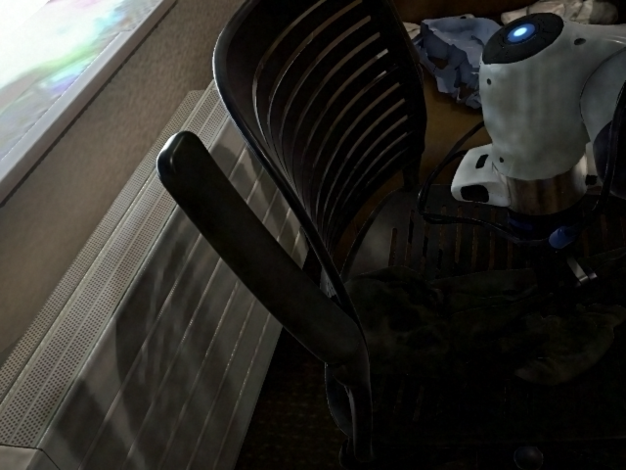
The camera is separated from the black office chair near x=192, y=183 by fifty-one centimetres.
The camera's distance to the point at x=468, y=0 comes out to one hundred fifty-seven centimetres.
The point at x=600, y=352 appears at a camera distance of eighty-two centimetres.
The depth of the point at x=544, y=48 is fifty-seven centimetres.
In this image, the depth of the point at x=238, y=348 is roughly one hundred eighteen centimetres.
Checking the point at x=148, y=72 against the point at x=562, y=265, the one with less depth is the point at x=562, y=265.
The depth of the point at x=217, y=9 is one hundred forty-two centimetres.
